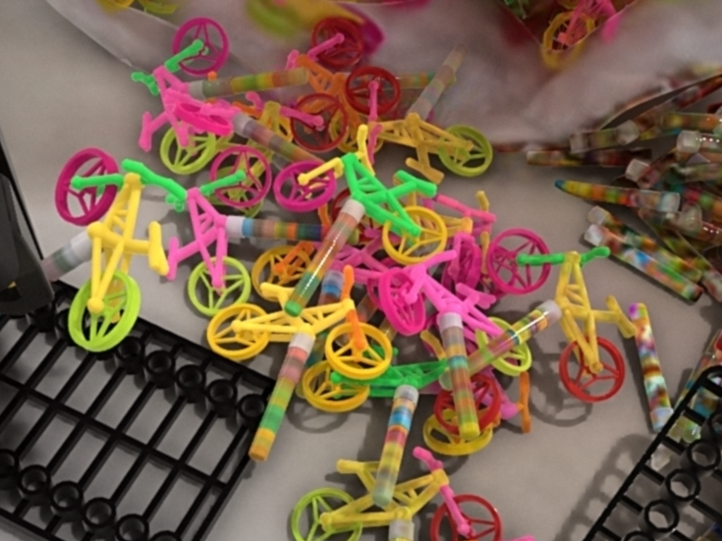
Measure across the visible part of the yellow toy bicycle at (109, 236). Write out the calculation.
Physical size ≈ 6.3 cm
Edges: (83, 347), (128, 160)
Apparent size = √((128 - 83)² + (347 - 160)²) = 192 px
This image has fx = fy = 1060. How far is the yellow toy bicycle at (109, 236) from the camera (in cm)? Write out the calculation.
Depth = focal length · physical size / apparent size = 1060 · 6.3 / 192 = 34.8 cm
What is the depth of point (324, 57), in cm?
53.9
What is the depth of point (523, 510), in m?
0.431
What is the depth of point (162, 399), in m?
0.448
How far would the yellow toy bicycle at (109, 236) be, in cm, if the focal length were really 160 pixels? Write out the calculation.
Depth = focal length · physical size / apparent size = 160 · 6.3 / 192 = 5.2 cm
